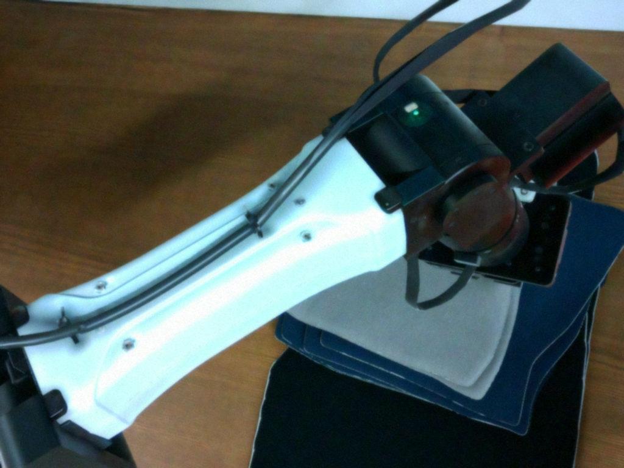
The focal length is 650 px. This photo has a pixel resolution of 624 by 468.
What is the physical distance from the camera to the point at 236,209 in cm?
31.3

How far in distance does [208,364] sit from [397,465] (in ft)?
0.765

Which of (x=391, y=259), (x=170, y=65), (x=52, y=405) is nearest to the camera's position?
(x=52, y=405)

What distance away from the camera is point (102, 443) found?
311 millimetres

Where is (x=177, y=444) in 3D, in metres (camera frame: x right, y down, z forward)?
(-0.143, 0.224, 0.694)

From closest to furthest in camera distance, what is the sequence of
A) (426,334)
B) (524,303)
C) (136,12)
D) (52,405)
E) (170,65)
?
1. (52,405)
2. (426,334)
3. (524,303)
4. (170,65)
5. (136,12)

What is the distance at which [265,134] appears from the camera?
844 millimetres

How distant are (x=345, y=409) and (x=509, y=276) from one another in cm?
27.1

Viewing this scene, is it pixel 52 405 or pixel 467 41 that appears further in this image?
pixel 467 41

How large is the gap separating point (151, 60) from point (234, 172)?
25.0cm

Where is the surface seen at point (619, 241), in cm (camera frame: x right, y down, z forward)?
(30.3, 0.7, 64.3)

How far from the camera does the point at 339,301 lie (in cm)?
64.7

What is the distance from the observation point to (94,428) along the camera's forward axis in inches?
11.66

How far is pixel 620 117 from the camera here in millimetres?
367

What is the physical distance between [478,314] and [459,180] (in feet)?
0.942

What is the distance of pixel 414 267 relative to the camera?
1.326 ft

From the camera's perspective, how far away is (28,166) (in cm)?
91.1

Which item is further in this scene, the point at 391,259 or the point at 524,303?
the point at 524,303

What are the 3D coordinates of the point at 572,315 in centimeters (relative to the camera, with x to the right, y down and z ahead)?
(24.8, 7.8, 62.2)

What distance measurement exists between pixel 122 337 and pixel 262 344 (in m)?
0.440

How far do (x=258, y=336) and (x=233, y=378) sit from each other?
0.053m

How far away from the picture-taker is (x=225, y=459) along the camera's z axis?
676 mm
